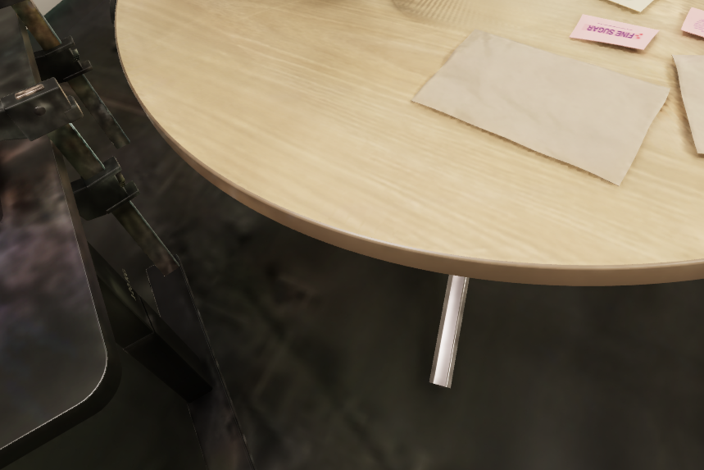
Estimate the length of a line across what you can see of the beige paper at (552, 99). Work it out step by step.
Real span ~ 16.3 cm
Endpoints: (449, 57), (644, 137)
Span in the image = sqrt((644 - 449)**2 + (137 - 57)**2) = 211 px
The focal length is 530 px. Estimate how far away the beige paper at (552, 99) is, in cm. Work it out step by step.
Distance from the camera = focal length * real span / span in the image = 530 * 16.3 / 211 = 40.9 cm
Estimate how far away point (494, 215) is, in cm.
36.3
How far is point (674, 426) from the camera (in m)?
0.882
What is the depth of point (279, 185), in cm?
40.8
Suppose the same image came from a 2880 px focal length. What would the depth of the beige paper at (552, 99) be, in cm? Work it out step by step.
Distance from the camera = focal length * real span / span in the image = 2880 * 16.3 / 211 = 222.5 cm
